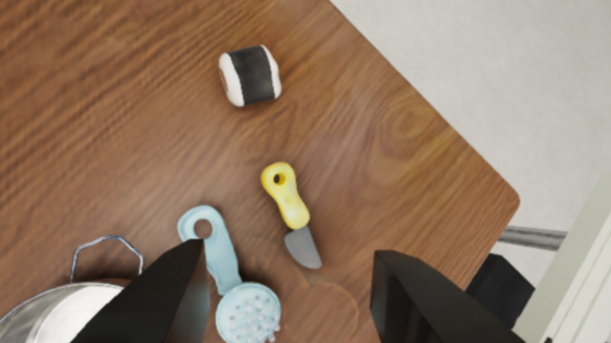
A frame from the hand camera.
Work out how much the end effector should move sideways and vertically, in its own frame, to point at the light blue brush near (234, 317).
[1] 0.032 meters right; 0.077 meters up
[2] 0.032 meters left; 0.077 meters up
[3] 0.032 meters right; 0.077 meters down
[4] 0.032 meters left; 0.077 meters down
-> [4] 0.032 meters left; 0.077 meters down
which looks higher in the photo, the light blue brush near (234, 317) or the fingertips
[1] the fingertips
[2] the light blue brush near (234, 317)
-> [1] the fingertips
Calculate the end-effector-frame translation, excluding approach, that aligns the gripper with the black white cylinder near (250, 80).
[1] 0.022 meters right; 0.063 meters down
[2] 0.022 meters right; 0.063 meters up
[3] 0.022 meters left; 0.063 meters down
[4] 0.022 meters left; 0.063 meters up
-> [4] 0.022 meters left; 0.063 meters up
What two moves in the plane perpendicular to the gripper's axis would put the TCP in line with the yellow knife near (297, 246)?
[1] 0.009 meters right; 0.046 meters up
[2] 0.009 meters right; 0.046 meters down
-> [2] 0.009 meters right; 0.046 meters down
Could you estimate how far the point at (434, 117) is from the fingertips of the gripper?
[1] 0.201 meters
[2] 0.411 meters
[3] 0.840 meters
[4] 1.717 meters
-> [1] 0.201 meters
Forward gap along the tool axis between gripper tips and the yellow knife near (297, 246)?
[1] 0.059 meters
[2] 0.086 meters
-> [2] 0.086 meters
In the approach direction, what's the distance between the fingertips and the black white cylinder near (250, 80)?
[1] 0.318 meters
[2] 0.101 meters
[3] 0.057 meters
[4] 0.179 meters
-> [2] 0.101 meters
